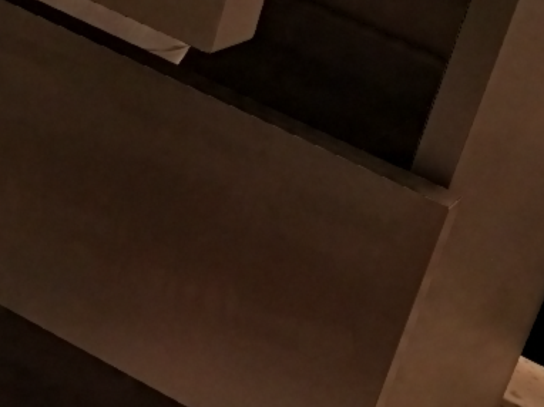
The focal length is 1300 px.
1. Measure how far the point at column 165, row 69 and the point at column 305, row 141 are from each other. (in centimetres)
7.4
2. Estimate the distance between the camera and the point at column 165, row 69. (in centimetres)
57.0
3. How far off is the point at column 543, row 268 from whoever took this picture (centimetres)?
101.3
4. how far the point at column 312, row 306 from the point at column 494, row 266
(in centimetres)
23.5
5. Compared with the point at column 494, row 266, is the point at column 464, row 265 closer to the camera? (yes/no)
yes
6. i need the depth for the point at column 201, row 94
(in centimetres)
55.8
